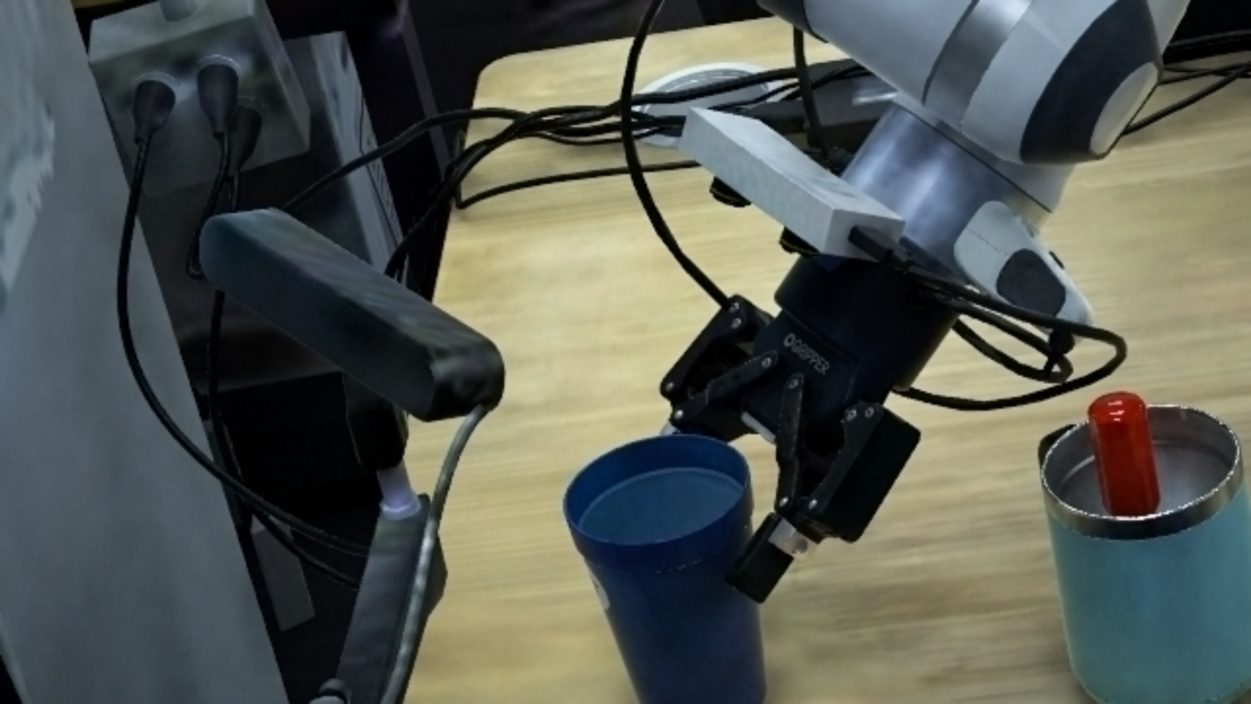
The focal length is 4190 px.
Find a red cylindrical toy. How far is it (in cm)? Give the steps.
Position in the image: (1142, 497)
Edge pixels: (1094, 459), (1152, 450)
Size in the image = √((1152 − 1094)² + (459 − 450)²) = 59 px
Real size ≈ 2.5 cm
Distance from the camera = focal length × real size / size in the image = 4190 × 2.5 / 59 = 177.5 cm
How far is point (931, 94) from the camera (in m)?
1.764
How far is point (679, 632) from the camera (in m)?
1.864
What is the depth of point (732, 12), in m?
3.110
